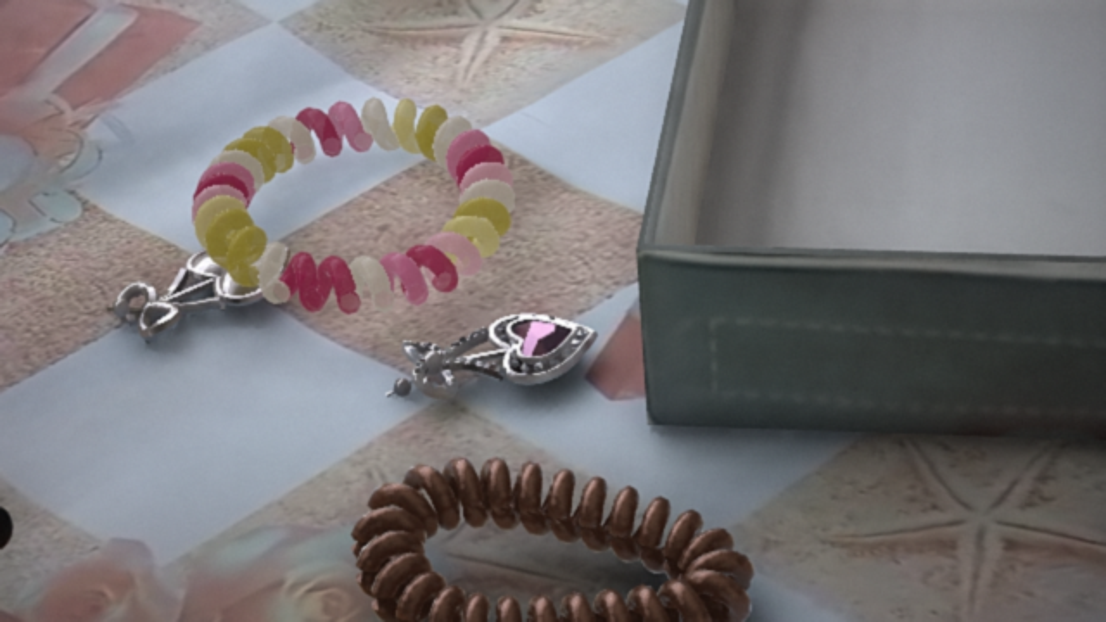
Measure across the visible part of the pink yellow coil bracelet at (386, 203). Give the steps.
True size: about 6.3 cm
Opposite edges: (193, 224), (513, 190)
Apparent size = sqrt((513 - 193)^2 + (224 - 190)^2) = 322 px
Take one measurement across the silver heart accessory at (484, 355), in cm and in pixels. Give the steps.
True size: about 3.5 cm
Opposite edges: (413, 367), (595, 337)
Apparent size = sqrt((595 - 413)^2 + (367 - 337)^2) = 184 px
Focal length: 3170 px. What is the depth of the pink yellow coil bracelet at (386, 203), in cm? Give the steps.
Distance from the camera = focal length * true size / apparent size = 3170 * 6.3 / 322 = 62.0 cm
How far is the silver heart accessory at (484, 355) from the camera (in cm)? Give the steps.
Distance from the camera = focal length * true size / apparent size = 3170 * 3.5 / 184 = 60.3 cm
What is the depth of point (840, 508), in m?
0.543
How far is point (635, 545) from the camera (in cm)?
52.7
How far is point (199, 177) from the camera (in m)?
0.649
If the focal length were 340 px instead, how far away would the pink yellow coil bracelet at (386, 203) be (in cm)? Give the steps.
Distance from the camera = focal length * true size / apparent size = 340 * 6.3 / 322 = 6.7 cm
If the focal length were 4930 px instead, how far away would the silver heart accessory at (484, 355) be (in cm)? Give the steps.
Distance from the camera = focal length * true size / apparent size = 4930 * 3.5 / 184 = 93.8 cm
